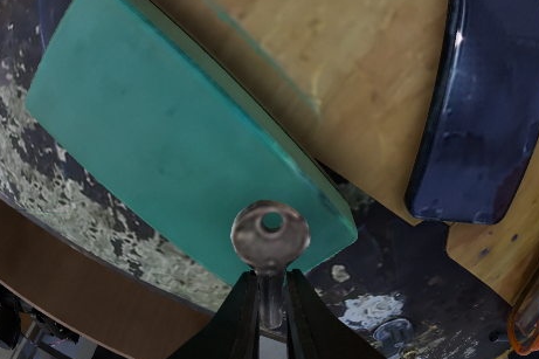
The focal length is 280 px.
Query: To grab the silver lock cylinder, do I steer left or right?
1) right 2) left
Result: 1
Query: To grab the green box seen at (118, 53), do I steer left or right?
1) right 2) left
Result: 2
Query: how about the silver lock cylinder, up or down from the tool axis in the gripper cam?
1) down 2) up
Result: 1
